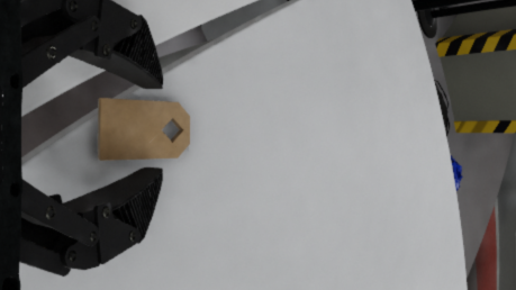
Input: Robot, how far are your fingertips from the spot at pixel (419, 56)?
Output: 40.7 centimetres
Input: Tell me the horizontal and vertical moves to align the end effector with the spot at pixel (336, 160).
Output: 11.2 centimetres right, 3.3 centimetres down
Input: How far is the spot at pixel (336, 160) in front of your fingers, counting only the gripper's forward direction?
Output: 15.9 centimetres
